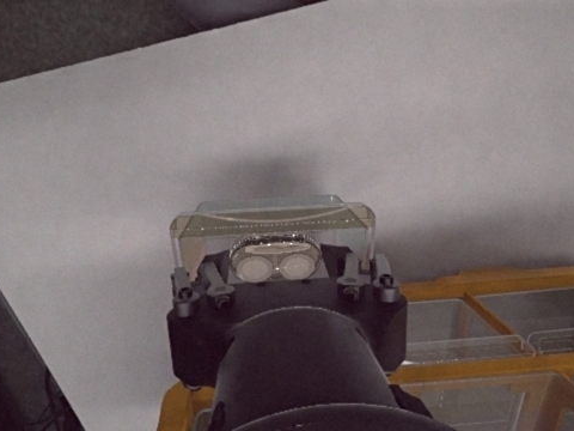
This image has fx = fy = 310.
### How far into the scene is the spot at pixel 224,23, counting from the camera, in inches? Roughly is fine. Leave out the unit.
23

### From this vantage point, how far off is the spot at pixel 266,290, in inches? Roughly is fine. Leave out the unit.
5

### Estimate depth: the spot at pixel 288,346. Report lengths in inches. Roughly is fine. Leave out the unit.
3

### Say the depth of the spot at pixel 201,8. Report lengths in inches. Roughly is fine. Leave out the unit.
22

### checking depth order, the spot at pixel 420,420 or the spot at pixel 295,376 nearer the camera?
spot at pixel 420,420

